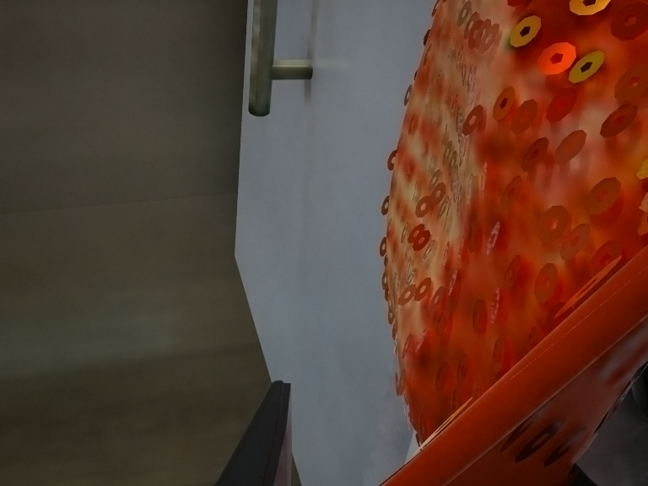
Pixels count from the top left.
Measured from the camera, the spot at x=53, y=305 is 67.5 centimetres away.
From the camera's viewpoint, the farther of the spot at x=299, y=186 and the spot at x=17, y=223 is the spot at x=17, y=223.
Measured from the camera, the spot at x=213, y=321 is 73.9 centimetres away.
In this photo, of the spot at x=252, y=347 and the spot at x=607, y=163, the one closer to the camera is the spot at x=607, y=163.
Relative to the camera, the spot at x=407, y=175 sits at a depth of 15.7 centimetres.
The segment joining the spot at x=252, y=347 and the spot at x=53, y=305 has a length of 20.2 centimetres.
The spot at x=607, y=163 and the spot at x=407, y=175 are 7.8 centimetres apart.
